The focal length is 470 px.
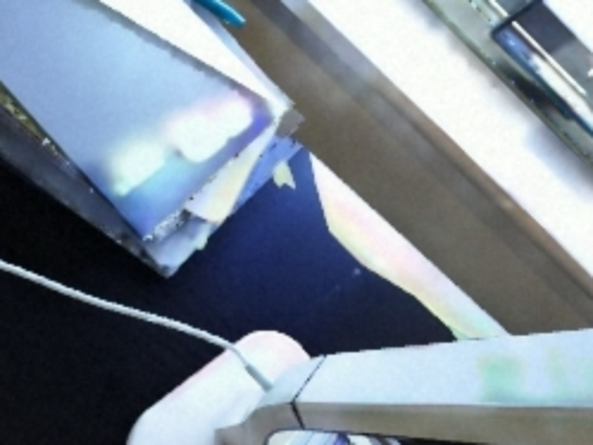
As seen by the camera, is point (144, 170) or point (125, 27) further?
point (125, 27)

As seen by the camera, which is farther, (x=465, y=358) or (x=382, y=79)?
(x=382, y=79)

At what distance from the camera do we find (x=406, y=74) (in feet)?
1.81

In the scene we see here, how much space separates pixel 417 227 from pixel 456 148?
0.14 metres

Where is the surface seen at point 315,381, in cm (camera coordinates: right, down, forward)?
(0.8, 8.2, 23.7)

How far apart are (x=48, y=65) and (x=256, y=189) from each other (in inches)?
7.72

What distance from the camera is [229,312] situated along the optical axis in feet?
1.23

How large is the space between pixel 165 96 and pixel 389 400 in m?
0.29

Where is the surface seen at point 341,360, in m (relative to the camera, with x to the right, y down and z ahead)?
(0.021, 0.072, 0.242)

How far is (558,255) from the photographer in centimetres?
57.0

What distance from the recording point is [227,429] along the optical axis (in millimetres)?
297

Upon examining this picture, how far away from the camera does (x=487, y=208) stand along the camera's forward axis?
2.002 ft

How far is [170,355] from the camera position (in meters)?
0.33

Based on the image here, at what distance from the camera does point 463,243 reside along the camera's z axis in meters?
0.65

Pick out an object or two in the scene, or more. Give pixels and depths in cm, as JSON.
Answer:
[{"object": "folder", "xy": [39, 39], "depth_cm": 34.1}, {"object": "white desk lamp", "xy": [515, 393], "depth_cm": 16.4}, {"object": "white lamp cable", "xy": [8, 267], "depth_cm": 25.0}]

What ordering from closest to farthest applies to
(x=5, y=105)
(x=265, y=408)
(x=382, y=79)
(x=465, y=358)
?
1. (x=465, y=358)
2. (x=265, y=408)
3. (x=5, y=105)
4. (x=382, y=79)

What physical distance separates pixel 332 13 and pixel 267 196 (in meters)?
0.20

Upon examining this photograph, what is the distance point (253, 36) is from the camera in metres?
0.60
